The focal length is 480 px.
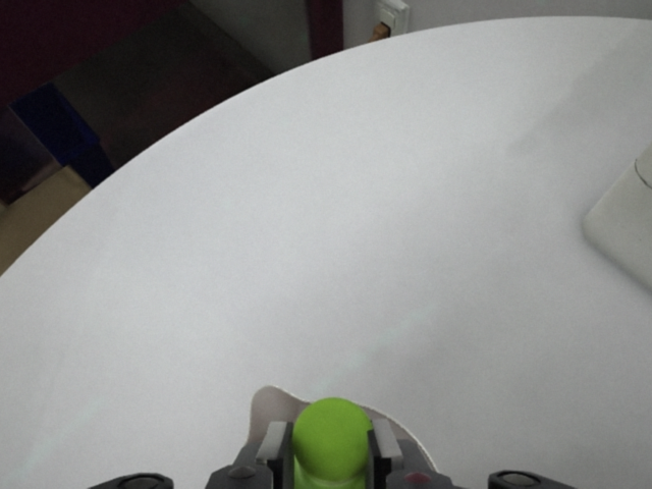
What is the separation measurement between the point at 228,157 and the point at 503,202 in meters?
0.194

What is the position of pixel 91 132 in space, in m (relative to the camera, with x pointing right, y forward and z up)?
(-0.530, 1.091, 0.252)

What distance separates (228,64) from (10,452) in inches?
53.57

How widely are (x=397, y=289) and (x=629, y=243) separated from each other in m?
0.138

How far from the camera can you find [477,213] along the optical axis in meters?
0.313

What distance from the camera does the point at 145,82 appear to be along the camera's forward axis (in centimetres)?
142.5

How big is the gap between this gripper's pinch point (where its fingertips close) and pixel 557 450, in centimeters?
17.0

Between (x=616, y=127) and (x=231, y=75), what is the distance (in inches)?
49.57

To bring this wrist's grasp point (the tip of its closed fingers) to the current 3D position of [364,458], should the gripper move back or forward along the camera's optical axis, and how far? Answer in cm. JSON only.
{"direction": "back", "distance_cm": 1.7}

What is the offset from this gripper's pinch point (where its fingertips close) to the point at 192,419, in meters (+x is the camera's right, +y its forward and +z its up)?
(-0.075, 0.127, -0.036)

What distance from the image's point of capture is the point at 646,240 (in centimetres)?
26.2

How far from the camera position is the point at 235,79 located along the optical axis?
1.414m

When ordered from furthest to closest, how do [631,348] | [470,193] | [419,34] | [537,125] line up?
1. [419,34]
2. [537,125]
3. [470,193]
4. [631,348]

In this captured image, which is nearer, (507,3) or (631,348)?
(631,348)

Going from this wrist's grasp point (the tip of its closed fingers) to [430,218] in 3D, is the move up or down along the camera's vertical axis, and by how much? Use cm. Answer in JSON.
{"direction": "up", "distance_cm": 7.6}

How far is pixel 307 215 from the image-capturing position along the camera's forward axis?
1.044 feet

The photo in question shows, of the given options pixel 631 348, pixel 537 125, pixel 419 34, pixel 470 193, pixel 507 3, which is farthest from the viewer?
pixel 507 3

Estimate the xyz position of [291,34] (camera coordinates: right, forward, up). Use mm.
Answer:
(-77, 1089, 481)

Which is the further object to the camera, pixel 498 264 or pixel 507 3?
pixel 507 3

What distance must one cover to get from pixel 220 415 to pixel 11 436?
0.369ft

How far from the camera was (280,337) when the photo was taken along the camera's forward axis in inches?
11.04

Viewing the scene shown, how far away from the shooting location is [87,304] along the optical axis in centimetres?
29.6

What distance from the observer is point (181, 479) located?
0.248m

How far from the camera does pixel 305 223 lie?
0.315 metres

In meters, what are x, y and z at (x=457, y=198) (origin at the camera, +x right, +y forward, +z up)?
(0.090, 0.319, 0.031)

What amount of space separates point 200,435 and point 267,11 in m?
1.074

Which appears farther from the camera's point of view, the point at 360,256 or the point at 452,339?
the point at 360,256
